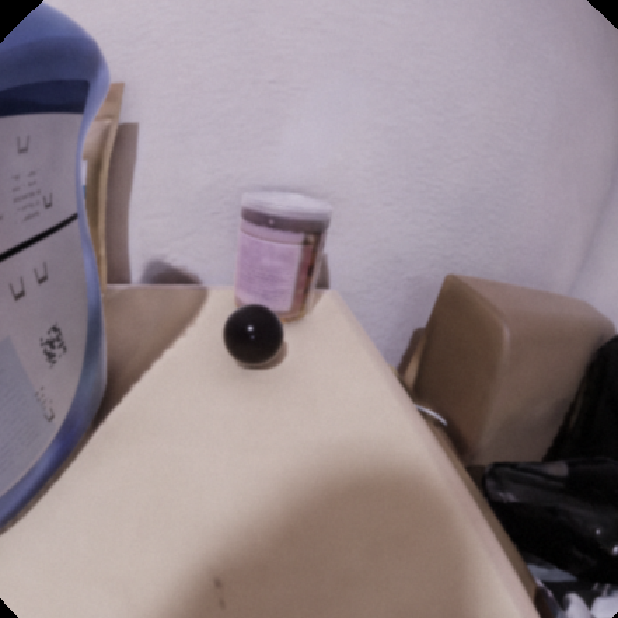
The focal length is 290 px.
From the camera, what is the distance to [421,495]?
14.9 centimetres

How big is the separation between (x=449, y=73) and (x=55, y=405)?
0.501 m

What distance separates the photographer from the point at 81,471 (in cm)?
11.4

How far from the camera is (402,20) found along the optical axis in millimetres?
209

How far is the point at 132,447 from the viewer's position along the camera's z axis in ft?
0.461

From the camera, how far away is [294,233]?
23.8 cm

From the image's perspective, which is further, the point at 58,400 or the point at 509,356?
the point at 509,356

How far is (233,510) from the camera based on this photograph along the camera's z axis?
0.125 meters

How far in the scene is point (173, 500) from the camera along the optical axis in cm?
12.1

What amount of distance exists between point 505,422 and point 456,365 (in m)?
0.096

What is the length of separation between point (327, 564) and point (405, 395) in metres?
0.156

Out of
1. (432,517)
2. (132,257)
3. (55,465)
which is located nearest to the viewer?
(55,465)

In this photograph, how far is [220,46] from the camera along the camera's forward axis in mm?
199

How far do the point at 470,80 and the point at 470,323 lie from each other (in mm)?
333

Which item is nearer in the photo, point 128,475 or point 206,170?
point 128,475

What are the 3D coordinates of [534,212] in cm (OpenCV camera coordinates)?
(43.1, -19.2, 41.7)

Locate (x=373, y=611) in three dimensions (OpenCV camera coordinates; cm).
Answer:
(3.1, 14.9, 8.3)
